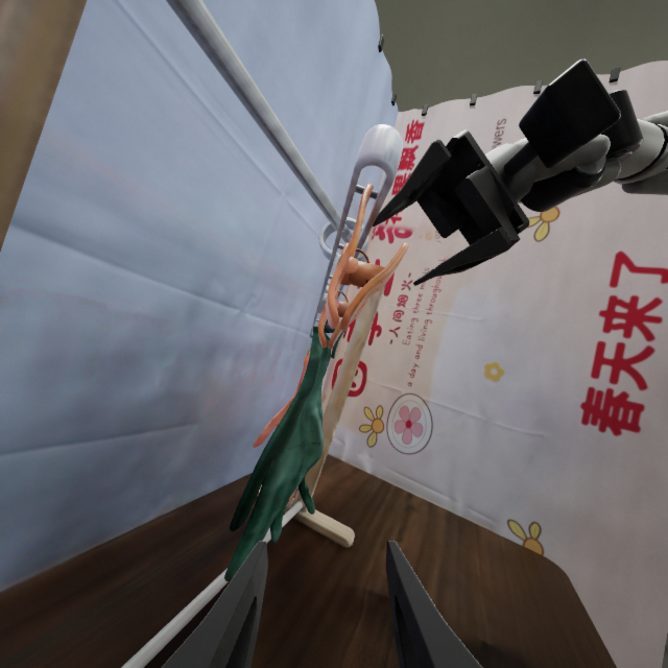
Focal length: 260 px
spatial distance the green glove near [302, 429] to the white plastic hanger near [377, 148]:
0.206 metres.
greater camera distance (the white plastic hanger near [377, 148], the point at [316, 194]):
The point at [316, 194].
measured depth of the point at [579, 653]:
0.341 metres.
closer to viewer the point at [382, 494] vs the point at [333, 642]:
The point at [333, 642].
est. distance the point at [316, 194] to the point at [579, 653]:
0.653 metres.
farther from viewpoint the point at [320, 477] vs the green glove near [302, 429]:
The point at [320, 477].
